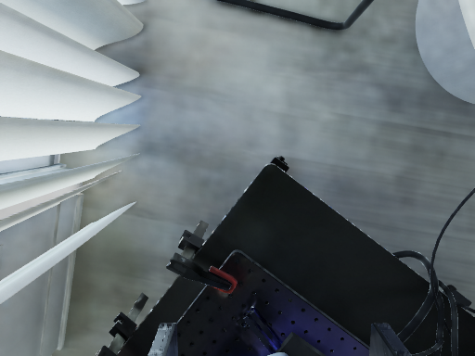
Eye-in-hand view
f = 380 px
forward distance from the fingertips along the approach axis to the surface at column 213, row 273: 37.6 cm
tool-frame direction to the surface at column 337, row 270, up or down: down
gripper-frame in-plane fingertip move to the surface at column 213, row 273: left by 5.2 cm, then down by 13.1 cm
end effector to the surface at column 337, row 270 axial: 38.7 cm
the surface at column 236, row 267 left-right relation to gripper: left
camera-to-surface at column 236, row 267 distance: 57.2 cm
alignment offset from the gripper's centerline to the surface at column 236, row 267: left by 1.8 cm, then down by 12.3 cm
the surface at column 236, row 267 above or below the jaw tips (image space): above
